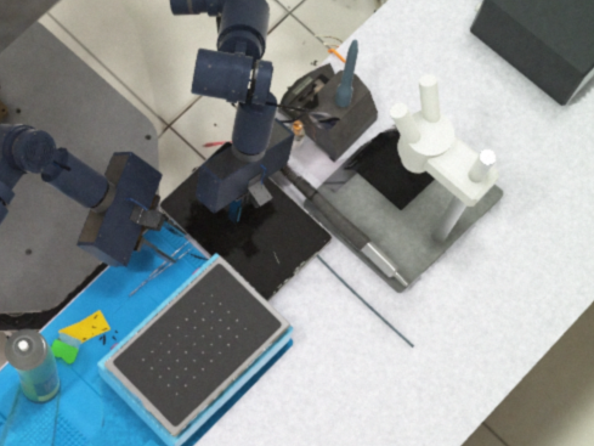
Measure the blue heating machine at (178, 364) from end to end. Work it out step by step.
Actual span ≈ 25.9 cm
Endpoints: (132, 409), (255, 290)
Span in the image = √((255 − 132)² + (409 − 290)²) = 171 px
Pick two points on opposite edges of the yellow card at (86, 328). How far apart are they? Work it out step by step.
Actual span ≈ 6.1 cm
Endpoints: (71, 336), (105, 319)
Span in the image = √((105 − 71)² + (336 − 319)²) = 38 px
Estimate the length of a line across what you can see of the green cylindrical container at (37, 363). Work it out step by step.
Actual span ≈ 5.9 cm
Endpoints: (18, 373), (54, 356)
Span in the image = √((54 − 18)² + (373 − 356)²) = 40 px
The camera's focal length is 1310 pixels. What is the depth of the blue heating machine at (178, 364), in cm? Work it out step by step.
Depth = focal length × actual span ÷ span in the image = 1310 × 25.9 ÷ 171 = 198.4 cm
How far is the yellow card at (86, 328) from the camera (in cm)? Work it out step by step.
Depth = focal length × actual span ÷ span in the image = 1310 × 6.1 ÷ 38 = 210.3 cm
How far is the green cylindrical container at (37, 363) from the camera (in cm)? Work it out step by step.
Depth = focal length × actual span ÷ span in the image = 1310 × 5.9 ÷ 40 = 193.2 cm
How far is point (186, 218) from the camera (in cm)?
214.9
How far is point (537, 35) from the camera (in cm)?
213.8
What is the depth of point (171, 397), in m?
1.945
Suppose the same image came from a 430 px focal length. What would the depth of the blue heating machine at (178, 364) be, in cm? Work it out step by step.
Depth = focal length × actual span ÷ span in the image = 430 × 25.9 ÷ 171 = 65.1 cm
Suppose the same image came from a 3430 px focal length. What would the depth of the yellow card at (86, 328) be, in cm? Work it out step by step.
Depth = focal length × actual span ÷ span in the image = 3430 × 6.1 ÷ 38 = 550.6 cm
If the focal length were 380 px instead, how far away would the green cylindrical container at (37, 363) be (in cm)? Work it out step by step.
Depth = focal length × actual span ÷ span in the image = 380 × 5.9 ÷ 40 = 56.0 cm
